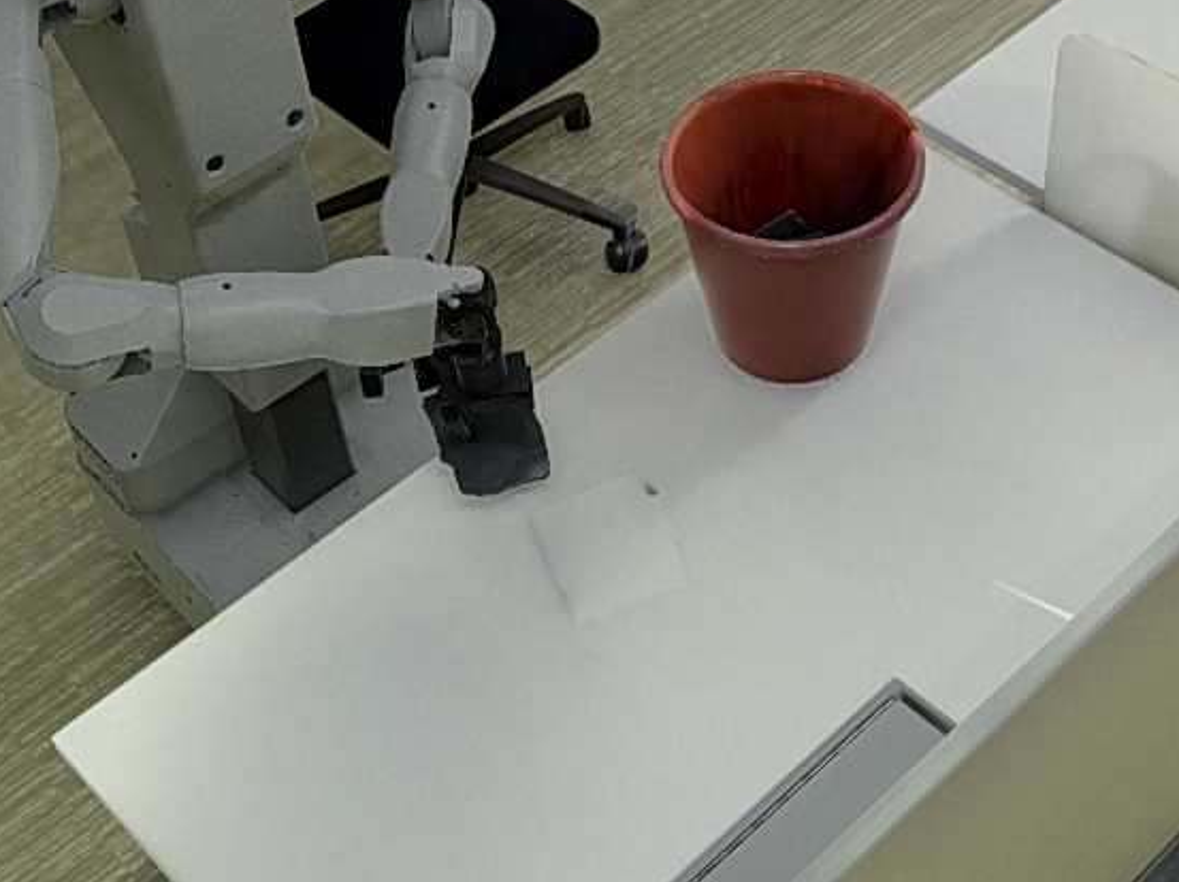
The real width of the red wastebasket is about 29cm.
